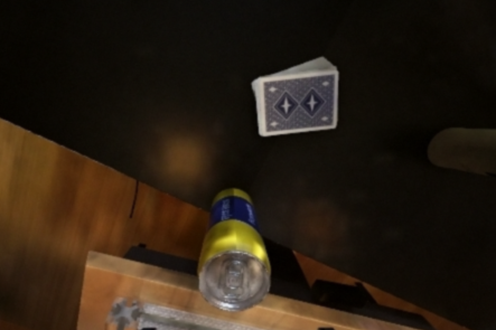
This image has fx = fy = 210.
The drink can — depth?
15.0 centimeters
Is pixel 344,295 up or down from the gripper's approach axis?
Down
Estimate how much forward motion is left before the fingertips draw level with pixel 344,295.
19.7 centimeters
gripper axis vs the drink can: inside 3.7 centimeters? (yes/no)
Yes
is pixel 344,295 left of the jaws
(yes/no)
No
